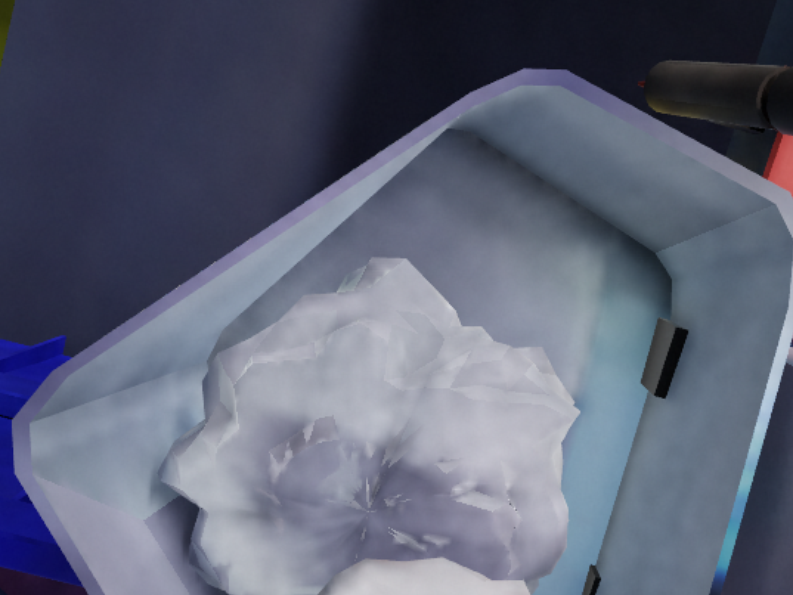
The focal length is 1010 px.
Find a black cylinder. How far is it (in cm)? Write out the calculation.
Position in the image: (705, 96)
Edges: (714, 122), (717, 62)
Size in pixels = √((717 − 714)² + (122 − 62)²) = 60 px
Real size ≈ 1.2 cm
Depth = focal length × real size ÷ size in pixels = 1010 × 1.2 ÷ 60 = 20.2 cm
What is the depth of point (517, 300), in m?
0.240
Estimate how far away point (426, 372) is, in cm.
18.1
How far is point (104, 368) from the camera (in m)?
0.180
